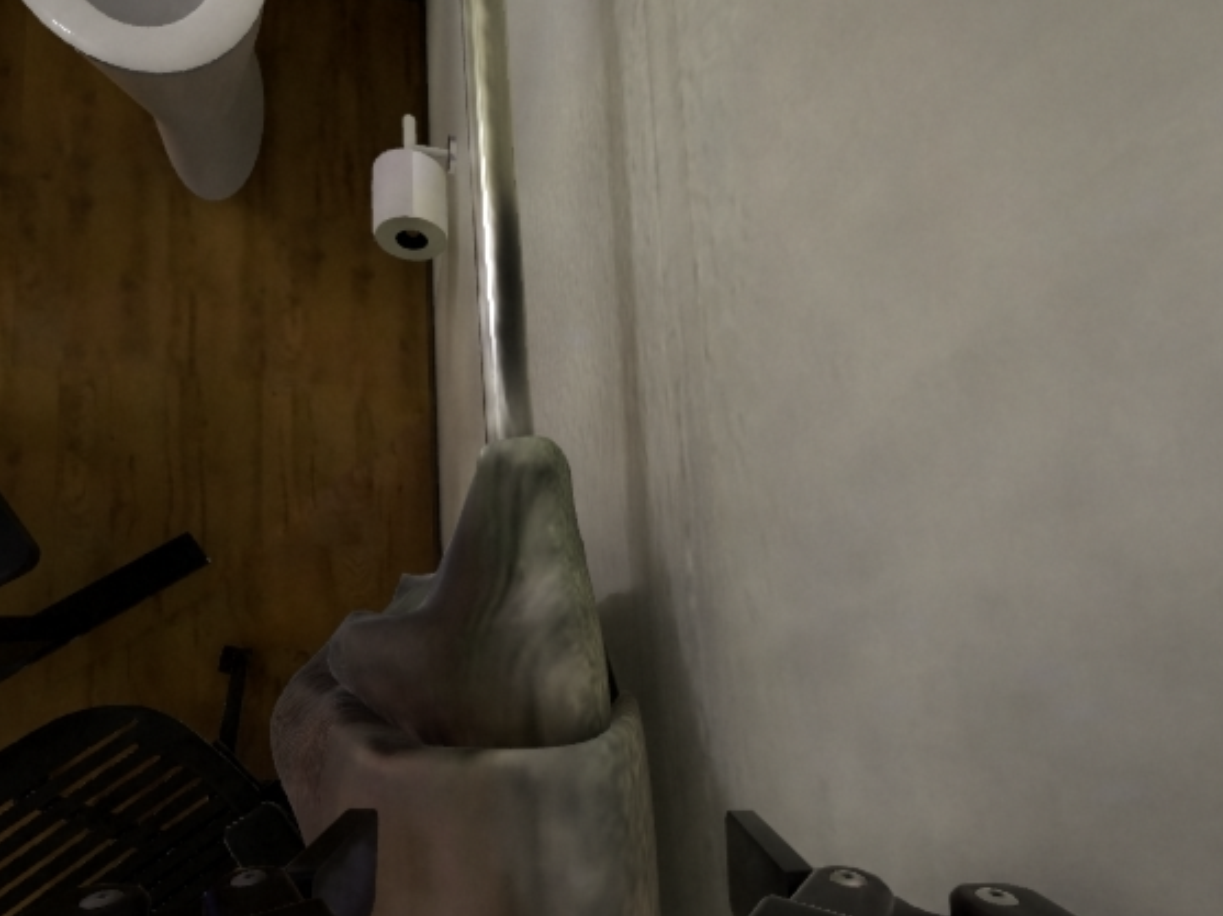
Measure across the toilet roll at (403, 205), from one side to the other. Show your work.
Real size ≈ 10.2 cm
Edge pixels: (373, 207), (445, 203)
Size in the image = √((445 − 373)² + (207 − 203)²) = 72 px
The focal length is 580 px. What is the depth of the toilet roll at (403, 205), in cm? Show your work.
Depth = focal length × real size / size in the image = 580 × 10.2 / 72 = 82.2 cm
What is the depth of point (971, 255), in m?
0.117
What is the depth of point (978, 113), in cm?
11.5
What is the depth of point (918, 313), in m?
0.129
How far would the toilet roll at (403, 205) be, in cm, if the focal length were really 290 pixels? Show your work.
Depth = focal length × real size / size in the image = 290 × 10.2 / 72 = 41.1 cm
